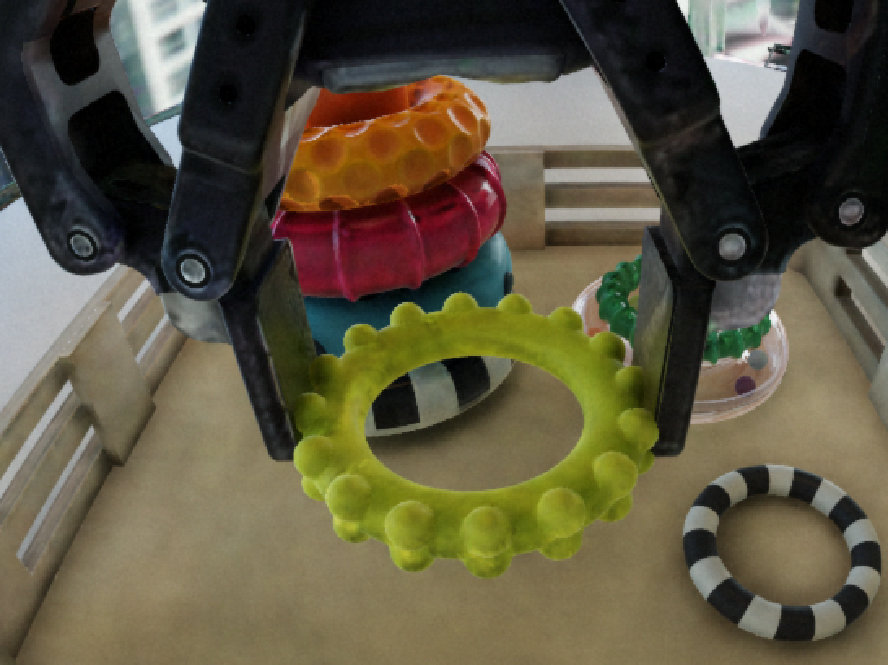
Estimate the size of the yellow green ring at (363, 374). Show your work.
Real span ~ 6.0 cm
Edges: (302, 435), (658, 435)
Span in the image = 658 - 302 = 356 px
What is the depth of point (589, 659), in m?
0.15
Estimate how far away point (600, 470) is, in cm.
10.2
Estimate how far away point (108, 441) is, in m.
0.22
